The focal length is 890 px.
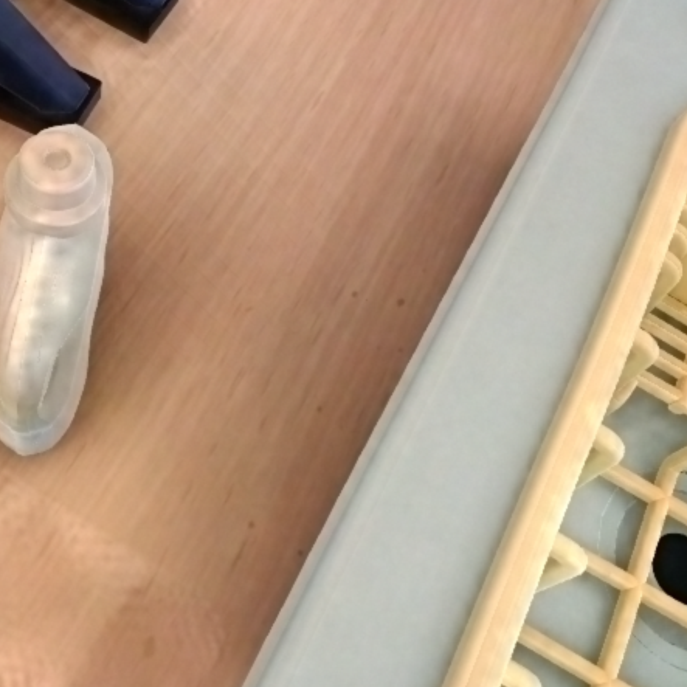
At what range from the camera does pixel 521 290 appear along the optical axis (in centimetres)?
19.4

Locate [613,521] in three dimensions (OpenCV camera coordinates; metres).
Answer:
(0.070, 0.046, 0.241)

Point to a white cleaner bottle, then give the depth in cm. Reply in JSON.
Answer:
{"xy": [65, 258], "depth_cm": 17.0}

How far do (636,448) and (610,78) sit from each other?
0.098m

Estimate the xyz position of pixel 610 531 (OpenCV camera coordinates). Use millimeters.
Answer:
(68, 48, 240)

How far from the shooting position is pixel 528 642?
215mm

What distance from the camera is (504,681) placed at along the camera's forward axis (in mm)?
157

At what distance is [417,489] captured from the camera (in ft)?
0.557

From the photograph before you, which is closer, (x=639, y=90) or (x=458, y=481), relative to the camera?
(x=458, y=481)

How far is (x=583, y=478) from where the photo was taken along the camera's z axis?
19.4 cm

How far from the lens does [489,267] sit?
194 mm

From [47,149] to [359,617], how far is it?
0.334 ft

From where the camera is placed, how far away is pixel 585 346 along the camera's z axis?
0.192 metres

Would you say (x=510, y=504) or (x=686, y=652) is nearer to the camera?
(x=510, y=504)

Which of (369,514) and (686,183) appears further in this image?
(686,183)

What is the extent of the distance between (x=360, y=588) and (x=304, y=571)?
0.012m

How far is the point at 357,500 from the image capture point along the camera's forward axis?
6.57 inches
